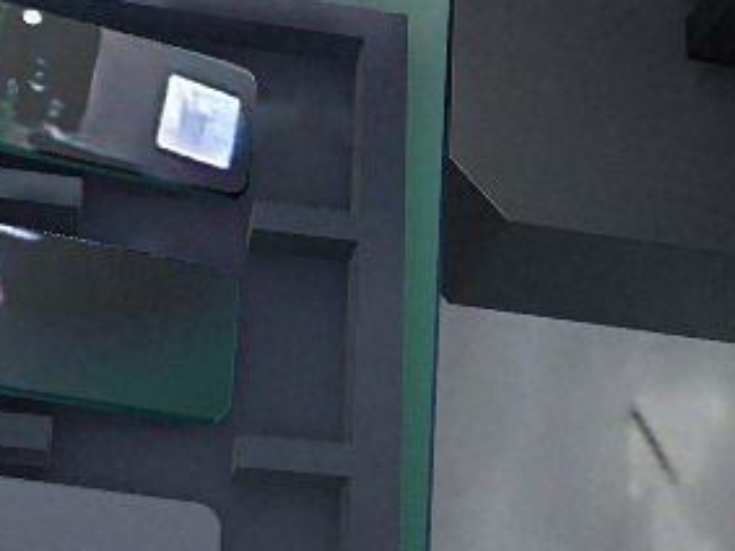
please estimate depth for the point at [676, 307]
4.5 feet
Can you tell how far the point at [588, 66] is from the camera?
4.3 feet
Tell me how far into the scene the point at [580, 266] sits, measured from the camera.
4.3 feet
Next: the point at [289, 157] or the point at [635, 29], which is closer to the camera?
The point at [289, 157]
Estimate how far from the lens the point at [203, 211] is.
2.0 feet
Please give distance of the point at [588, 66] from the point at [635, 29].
0.3 feet
